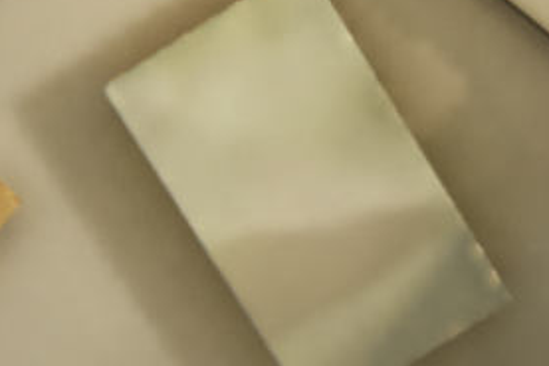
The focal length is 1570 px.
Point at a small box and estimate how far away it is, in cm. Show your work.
Pixel: (343, 226)
Edges: (203, 23), (414, 360)
Apparent span = √((414 - 203)² + (360 - 23)²) = 398 px
Real span ≈ 9.5 cm
Distance from the camera = focal length · real span / apparent span = 1570 · 9.5 / 398 = 37.5 cm
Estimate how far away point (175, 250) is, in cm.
40.5
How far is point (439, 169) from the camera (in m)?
0.405
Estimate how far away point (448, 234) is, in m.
0.375
